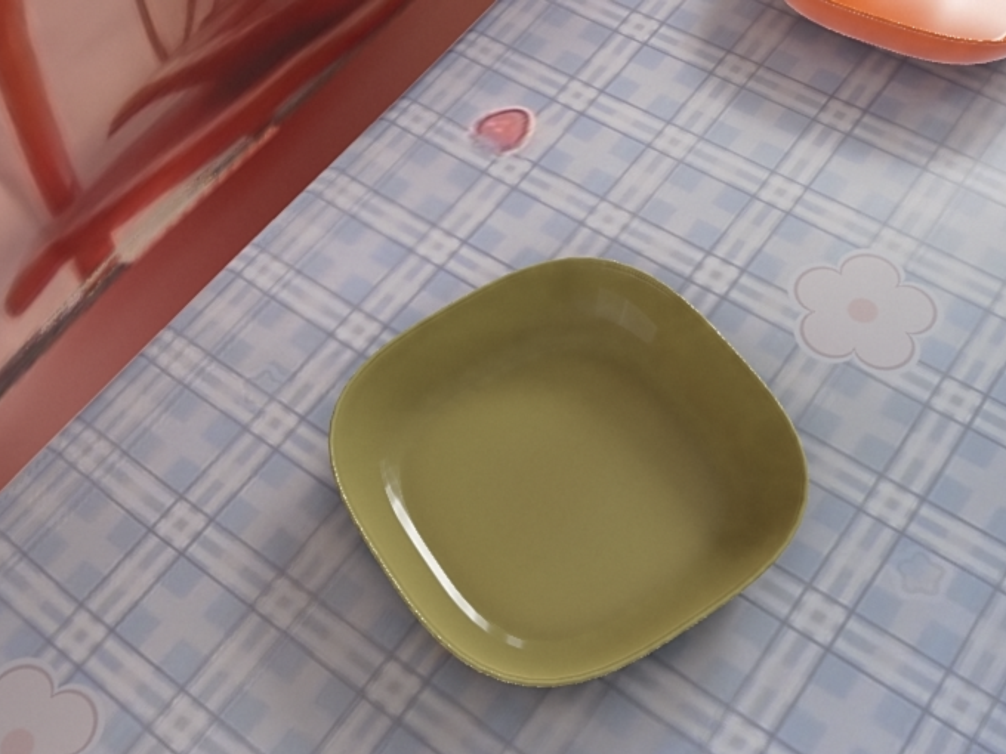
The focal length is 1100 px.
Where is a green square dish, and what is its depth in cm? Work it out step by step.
Position in the image: (604, 422)
Edge pixels: (392, 582), (738, 351)
Size in pixels = √((738 - 392)² + (582 - 351)²) = 416 px
Actual size ≈ 14.6 cm
Distance from the camera = focal length × actual size / size in pixels = 1100 × 14.6 / 416 = 38.6 cm
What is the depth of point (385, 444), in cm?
40.6
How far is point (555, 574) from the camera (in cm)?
38.2
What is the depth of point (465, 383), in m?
0.42
